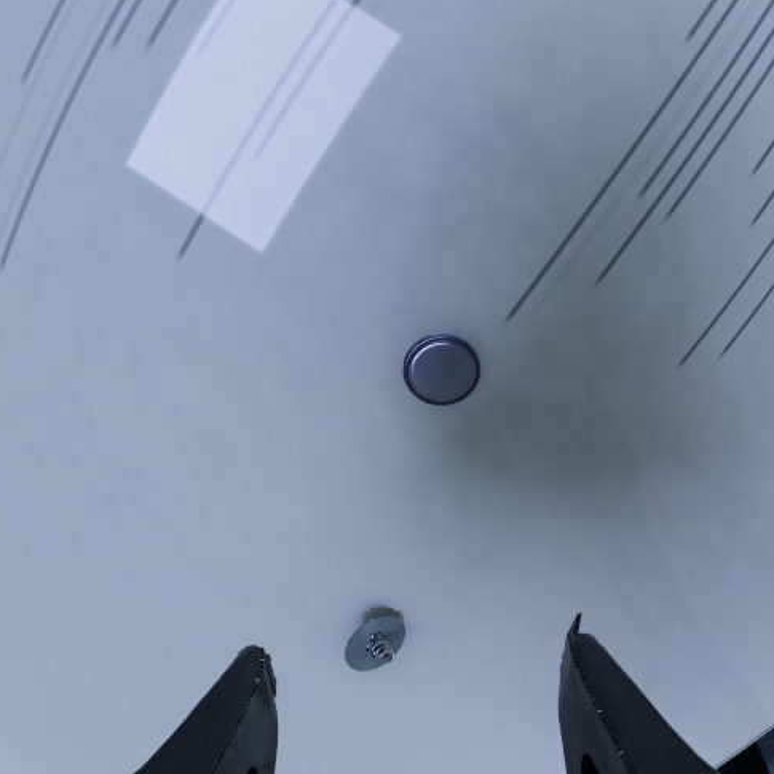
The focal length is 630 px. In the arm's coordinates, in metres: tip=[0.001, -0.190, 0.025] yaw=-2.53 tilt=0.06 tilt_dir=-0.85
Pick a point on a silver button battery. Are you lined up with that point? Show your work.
Silver button battery: pixel (431, 366)
Spot straight below the gripper: (419, 426)
Offset right in the image: about 0.003 m
Offset up in the image: about 0.020 m
Image right, in the arm's axes = (cos(yaw), sin(yaw)) = (cos(-2.53), sin(-2.53)) = (-0.819, -0.574)
Image up, in the arm's axes = (-sin(yaw), cos(yaw)) = (0.574, -0.819)
Move = offset right * image right + offset up * image up = 0.003 * (-0.819, -0.574) + 0.020 * (0.574, -0.819) = (0.009, -0.018) m
Target = tip + move = (0.001, -0.190) + (0.009, -0.018) = (0.010, -0.208) m
Length of the move = sqrt(0.009^2 + (-0.018)^2) = 0.02012 m
Lined up (within 0.02 m)? 0.02012 >= 0.02, so no
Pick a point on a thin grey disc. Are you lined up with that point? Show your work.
Thin grey disc: pixel (367, 655)
Spot straight below the gripper: (419, 426)
Offset right in the image: about -0.018 m
Offset up in the image: about -0.081 m
Image right, in the arm's axes = (cos(yaw), sin(yaw)) = (cos(-2.53), sin(-2.53)) = (-0.819, -0.574)
Image up, in the arm's axes = (-sin(yaw), cos(yaw)) = (0.574, -0.819)
Move = offset right * image right + offset up * image up = -0.018 * (-0.819, -0.574) + (-0.081) * (0.574, -0.819) = (-0.032, 0.077) m
Target = tip + move = (0.001, -0.190) + (-0.032, 0.077) = (-0.031, -0.113) m
Length of the move = sqrt((-0.032)^2 + 0.077^2) = 0.083 m
Lined up (within 0.02 m)? 0.083 >= 0.02, so no
